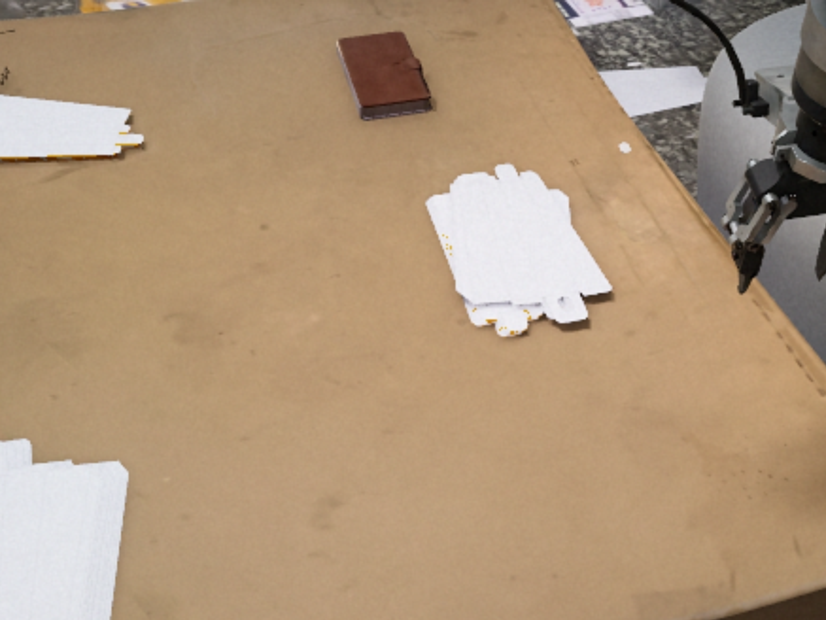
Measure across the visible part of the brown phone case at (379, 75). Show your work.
Real span ~ 9.1 cm
Endpoints: (346, 80), (423, 69)
Apparent span = sqrt((423 - 346)**2 + (80 - 69)**2) = 78 px
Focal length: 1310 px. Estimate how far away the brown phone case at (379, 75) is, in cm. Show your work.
Depth = focal length * real span / apparent span = 1310 * 9.1 / 78 = 152.8 cm
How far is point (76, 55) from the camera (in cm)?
157.5
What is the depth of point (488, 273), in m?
1.251
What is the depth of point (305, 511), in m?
1.032
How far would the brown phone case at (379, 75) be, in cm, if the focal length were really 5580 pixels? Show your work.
Depth = focal length * real span / apparent span = 5580 * 9.1 / 78 = 651.0 cm
